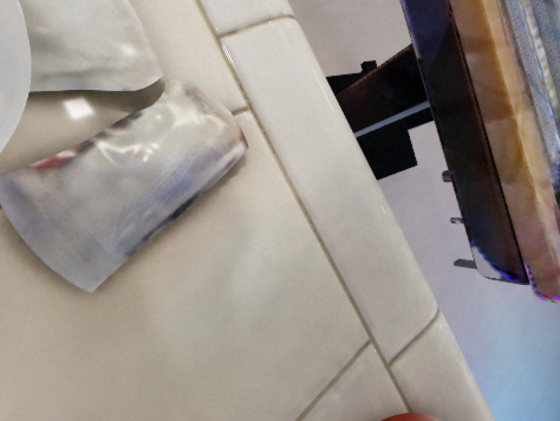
Prompt: Does the camera see the spot at column 399, row 131 at a greater distance than the spot at column 45, row 215? Answer yes or no.
Response: Yes

Prompt: distance from camera to the spot at column 45, row 162 in cm? Answer in a sentence.
Response: Along the camera's viewing axis, the spot at column 45, row 162 is 7.6 cm out.

Prompt: Depth reading at the spot at column 147, row 53 in cm? Answer in a sentence.
Response: The camera is separated from the spot at column 147, row 53 by 8.4 cm.

Prompt: At what distance from the camera does the spot at column 145, row 219 appear in cm? Answer in a sentence.
Response: The spot at column 145, row 219 lies at roughly 9.0 cm from the camera.

Prompt: Let me know the depth of the spot at column 51, row 238. In cm, please. Answer in a sentence.
Response: Relative to the camera, the spot at column 51, row 238 sits at a depth of 8.0 cm.

Prompt: What depth does the camera see the spot at column 83, row 1 at in cm? Answer in a sentence.
Response: The range from the camera to the spot at column 83, row 1 is 8.0 cm.

